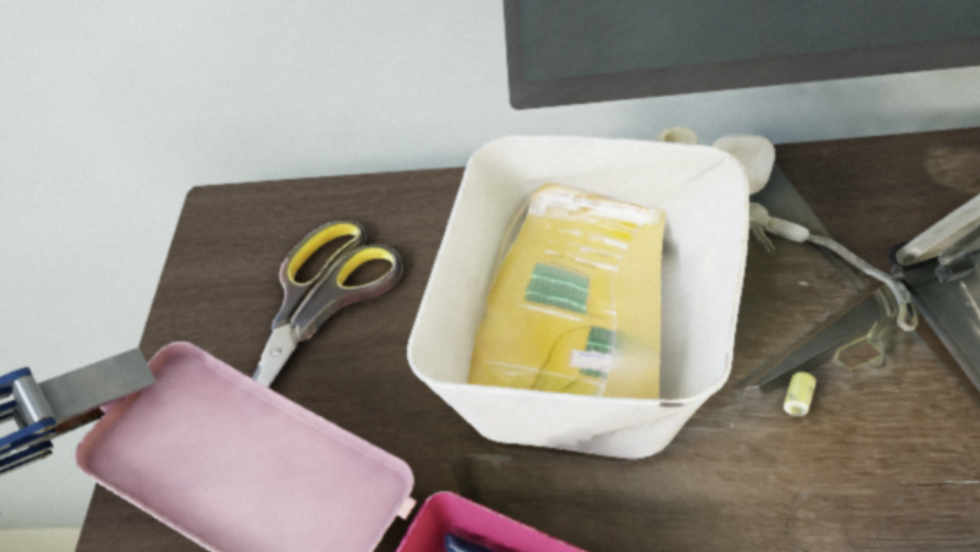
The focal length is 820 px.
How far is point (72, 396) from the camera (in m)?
0.421
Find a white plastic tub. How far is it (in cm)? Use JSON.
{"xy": [481, 227], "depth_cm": 49.7}
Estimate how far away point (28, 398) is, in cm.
39.2
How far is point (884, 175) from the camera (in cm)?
56.1
